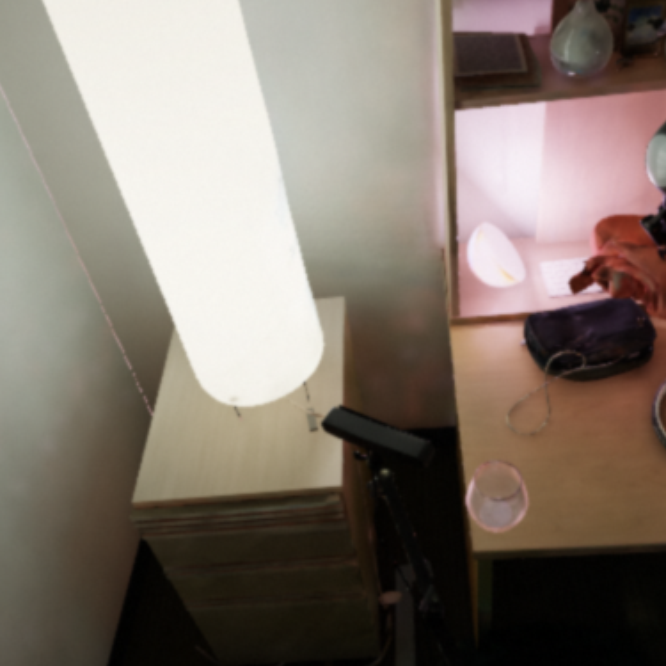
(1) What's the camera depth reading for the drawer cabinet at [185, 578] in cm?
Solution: 158 centimetres.
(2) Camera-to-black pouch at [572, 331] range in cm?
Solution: 149 centimetres.
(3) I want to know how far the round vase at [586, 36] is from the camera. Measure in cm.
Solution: 124 centimetres.
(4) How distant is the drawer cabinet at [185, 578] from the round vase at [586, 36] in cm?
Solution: 127 centimetres.
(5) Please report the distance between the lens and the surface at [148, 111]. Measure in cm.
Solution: 106 centimetres.
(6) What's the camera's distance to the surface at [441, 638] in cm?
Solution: 99 centimetres.
